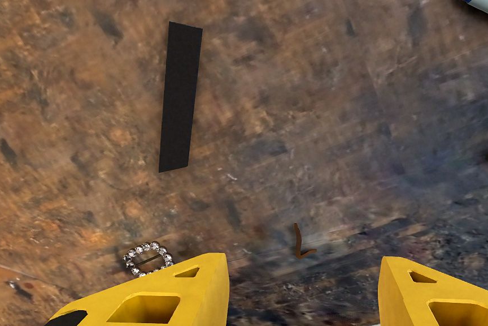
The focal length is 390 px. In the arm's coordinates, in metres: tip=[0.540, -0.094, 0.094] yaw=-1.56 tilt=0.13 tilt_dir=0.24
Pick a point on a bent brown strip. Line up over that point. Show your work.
Bent brown strip: at (297, 231)
Spot straight below the gripper: (311, 118)
Error right in the picture ≈ -0.007 m
Error up in the picture ≈ -0.069 m
Picture right, in the arm's axes = (cos(yaw), sin(yaw)) = (cos(-1.56), sin(-1.56)) = (0.011, -1.000)
Picture up, in the arm's axes = (-sin(yaw), cos(yaw)) = (1.000, 0.011)
Move = error right · picture right + error up · picture up = -0.007 · (0.011, -1.000) + (-0.069) · (1.000, 0.011) = (-0.069, 0.006) m
New position = tip + move = (0.540, -0.094) + (-0.069, 0.006) = (0.471, -0.088) m
Length of the move = √((-0.069)² + 0.006²) = 0.069 m
Lined up before moving (within 0.02 m)? 0.069 ≥ 0.02, so no
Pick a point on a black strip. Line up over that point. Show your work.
Black strip: at (181, 65)
Spot straight below the gripper: (311, 118)
Error right in the picture ≈ -0.064 m
Error up in the picture ≈ 0.027 m
Picture right, in the arm's axes = (cos(yaw), sin(yaw)) = (cos(-1.56), sin(-1.56)) = (0.011, -1.000)
Picture up, in the arm's axes = (-sin(yaw), cos(yaw)) = (1.000, 0.011)
Move = error right · picture right + error up · picture up = -0.064 · (0.011, -1.000) + 0.027 · (1.000, 0.011) = (0.026, 0.064) m
New position = tip + move = (0.540, -0.094) + (0.026, 0.064) = (0.566, -0.030) m
Length of the move = √(0.026² + 0.064²) = 0.069 m
Lined up before moving (within 0.02 m)? 0.069 ≥ 0.02, so no
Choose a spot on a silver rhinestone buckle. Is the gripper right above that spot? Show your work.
Silver rhinestone buckle: at (129, 254)
Spot straight below the gripper: (311, 118)
Error right in the picture ≈ -0.113 m
Error up in the picture ≈ -0.092 m
Picture right, in the arm's axes = (cos(yaw), sin(yaw)) = (cos(-1.56), sin(-1.56)) = (0.011, -1.000)
Picture up, in the arm's axes = (-sin(yaw), cos(yaw)) = (1.000, 0.011)
Move = error right · picture right + error up · picture up = -0.113 · (0.011, -1.000) + (-0.092) · (1.000, 0.011) = (-0.093, 0.112) m
New position = tip + move = (0.540, -0.094) + (-0.093, 0.112) = (0.447, 0.018) m
Length of the move = √((-0.093)² + 0.112²) = 0.146 m
Lined up (within 0.02 m)? 0.146 ≥ 0.02, so no
